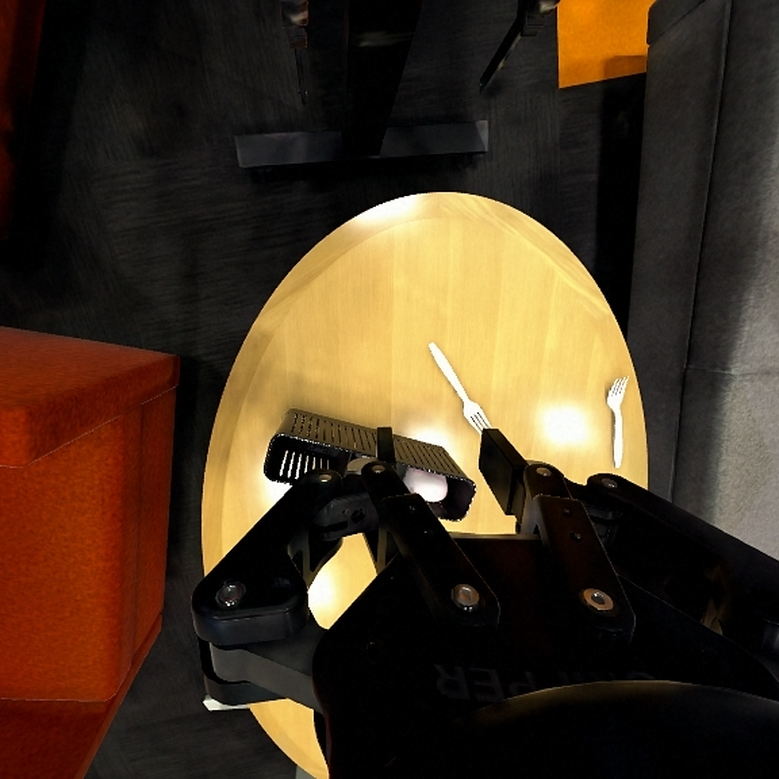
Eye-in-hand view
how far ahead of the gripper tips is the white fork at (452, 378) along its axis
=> 33.5 centimeters
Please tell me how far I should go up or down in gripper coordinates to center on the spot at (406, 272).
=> 8.3 centimeters up
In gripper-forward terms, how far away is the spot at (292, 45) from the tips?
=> 22.1 centimeters
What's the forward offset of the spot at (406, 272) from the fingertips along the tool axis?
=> 34.4 centimeters
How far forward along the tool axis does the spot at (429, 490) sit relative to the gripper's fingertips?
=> 23.8 centimeters
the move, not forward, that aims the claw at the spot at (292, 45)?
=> 9.9 centimeters left, then 26.6 centimeters up
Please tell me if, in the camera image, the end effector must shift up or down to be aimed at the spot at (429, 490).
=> down
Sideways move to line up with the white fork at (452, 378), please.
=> 8.9 centimeters right
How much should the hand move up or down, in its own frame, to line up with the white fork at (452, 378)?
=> 6.2 centimeters down
